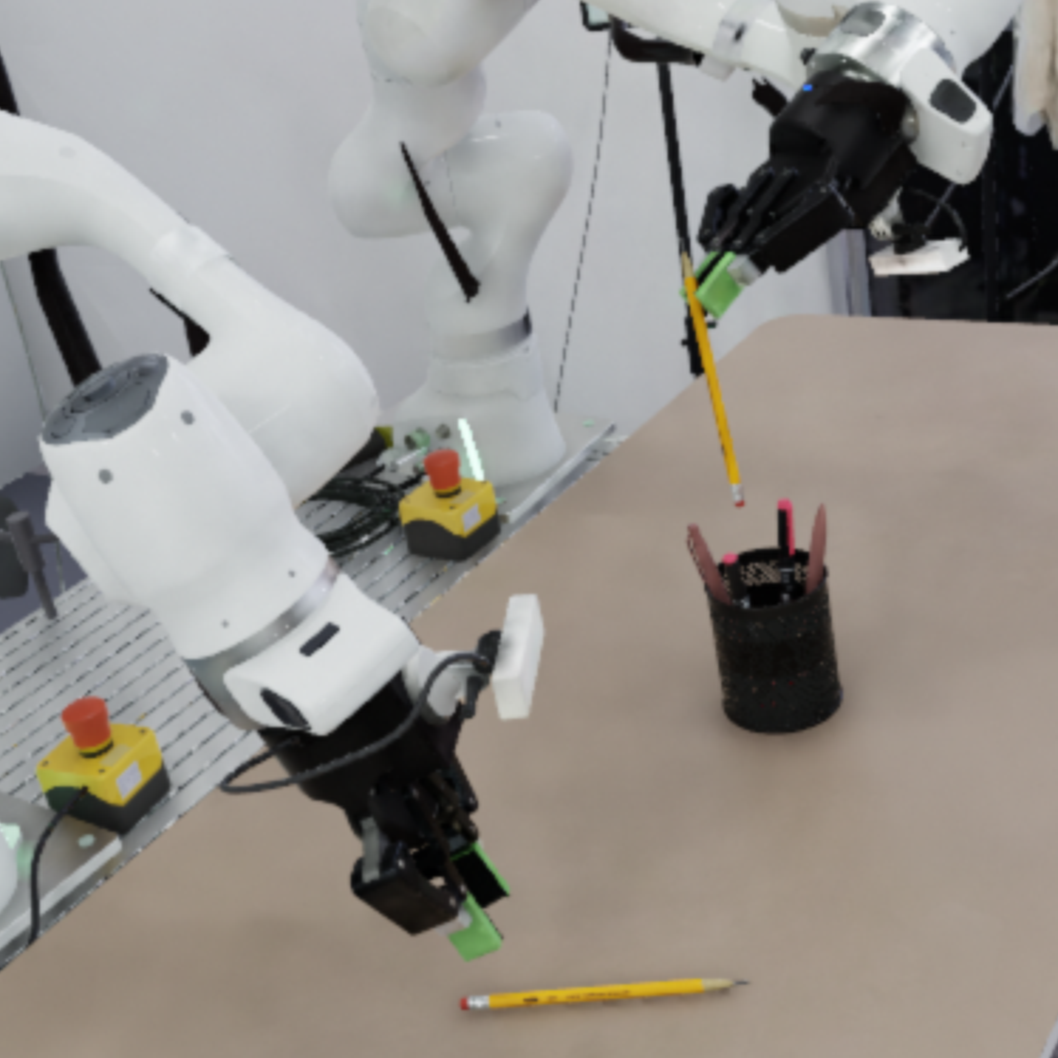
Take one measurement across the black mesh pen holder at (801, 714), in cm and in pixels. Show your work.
True size ≈ 12.6 cm
Edges: (762, 549), (788, 732)
Apparent size = √((788 − 762)² + (732 − 549)²) = 185 px
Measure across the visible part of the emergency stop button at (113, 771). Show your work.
True size ≈ 9.9 cm
Edges: (57, 744), (164, 795)
Apparent size = √((164 − 57)² + (795 − 744)²) = 119 px
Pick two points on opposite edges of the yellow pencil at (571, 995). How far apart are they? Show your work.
True size ≈ 16.0 cm
Edges: (461, 1004), (749, 981)
Apparent size = √((749 − 461)² + (1004 − 981)²) = 289 px
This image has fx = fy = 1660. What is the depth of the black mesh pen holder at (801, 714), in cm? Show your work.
Distance = focal length × true size ÷ apparent size = 1660 × 12.6 ÷ 185 = 113.1 cm
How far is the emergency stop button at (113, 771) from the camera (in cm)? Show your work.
Distance = focal length × true size ÷ apparent size = 1660 × 9.9 ÷ 119 = 138.1 cm
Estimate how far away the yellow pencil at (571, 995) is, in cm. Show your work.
Distance = focal length × true size ÷ apparent size = 1660 × 16.0 ÷ 289 = 91.9 cm
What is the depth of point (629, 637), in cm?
125.8
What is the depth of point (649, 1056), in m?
0.871
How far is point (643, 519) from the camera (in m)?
1.432
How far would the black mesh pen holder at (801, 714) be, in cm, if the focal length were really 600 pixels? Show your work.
Distance = focal length × true size ÷ apparent size = 600 × 12.6 ÷ 185 = 40.9 cm
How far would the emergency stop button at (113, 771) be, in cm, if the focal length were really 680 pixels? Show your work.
Distance = focal length × true size ÷ apparent size = 680 × 9.9 ÷ 119 = 56.6 cm
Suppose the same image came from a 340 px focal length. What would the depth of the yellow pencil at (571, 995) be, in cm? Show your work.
Distance = focal length × true size ÷ apparent size = 340 × 16.0 ÷ 289 = 18.8 cm
